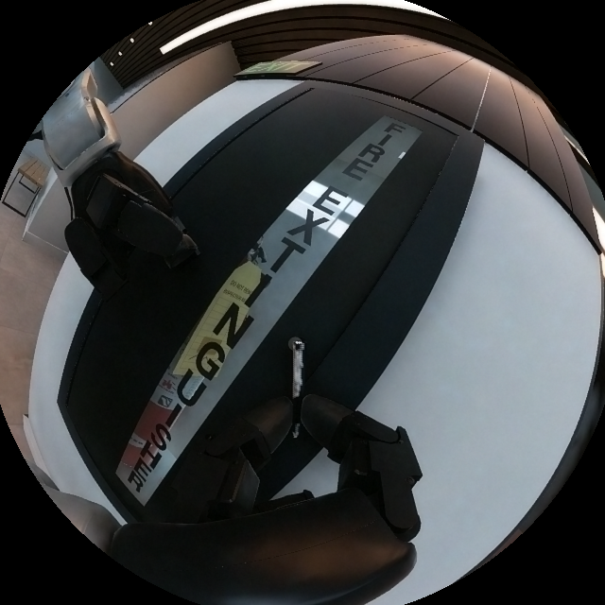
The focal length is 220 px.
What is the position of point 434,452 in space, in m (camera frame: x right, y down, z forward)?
(0.119, 0.135, 0.141)

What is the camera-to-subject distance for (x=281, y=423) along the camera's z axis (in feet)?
0.329

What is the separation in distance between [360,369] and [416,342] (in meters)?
0.075

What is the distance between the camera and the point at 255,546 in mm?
25

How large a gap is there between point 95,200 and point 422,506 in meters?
0.360

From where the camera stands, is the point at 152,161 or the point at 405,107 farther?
the point at 152,161

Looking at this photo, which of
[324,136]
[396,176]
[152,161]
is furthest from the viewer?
[152,161]

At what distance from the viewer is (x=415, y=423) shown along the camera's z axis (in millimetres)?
152

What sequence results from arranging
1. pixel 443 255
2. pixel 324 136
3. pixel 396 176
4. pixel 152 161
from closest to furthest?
pixel 443 255 → pixel 396 176 → pixel 324 136 → pixel 152 161

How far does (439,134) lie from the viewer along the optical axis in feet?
0.562

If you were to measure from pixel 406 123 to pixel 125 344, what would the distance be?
389 mm

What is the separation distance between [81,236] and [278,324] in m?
0.154

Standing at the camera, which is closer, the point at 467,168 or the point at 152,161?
the point at 467,168

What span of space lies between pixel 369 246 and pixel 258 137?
7.16 inches

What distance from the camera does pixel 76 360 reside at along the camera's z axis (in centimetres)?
16.8

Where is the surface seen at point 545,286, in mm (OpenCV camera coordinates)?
(303, -19, 151)

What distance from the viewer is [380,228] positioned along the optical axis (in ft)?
0.501

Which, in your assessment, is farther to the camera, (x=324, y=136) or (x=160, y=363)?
(x=324, y=136)

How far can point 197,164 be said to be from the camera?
20.2cm

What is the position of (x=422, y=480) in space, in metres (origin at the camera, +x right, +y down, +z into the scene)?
(0.111, 0.165, 0.134)

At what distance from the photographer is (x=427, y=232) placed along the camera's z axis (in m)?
0.142

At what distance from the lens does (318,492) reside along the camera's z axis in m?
0.147

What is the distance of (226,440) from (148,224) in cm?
11.5
